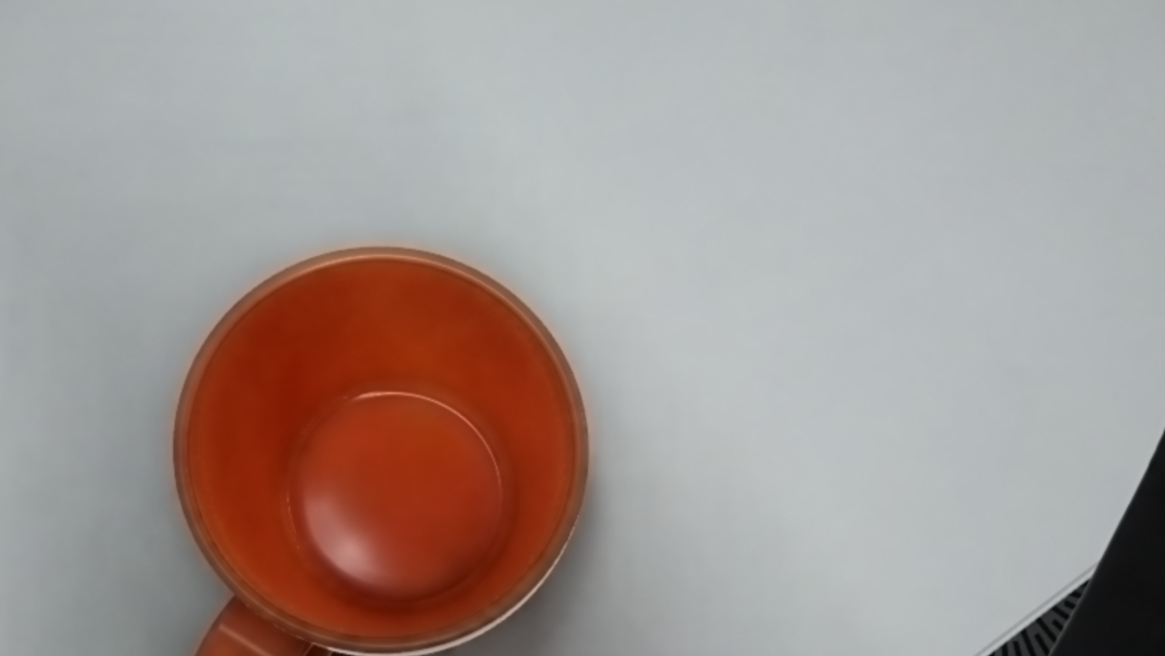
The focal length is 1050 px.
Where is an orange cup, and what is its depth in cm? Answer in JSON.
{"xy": [412, 447], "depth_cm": 18.8}
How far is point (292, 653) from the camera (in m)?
0.144
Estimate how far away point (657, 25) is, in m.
0.209
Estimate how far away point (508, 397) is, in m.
0.178
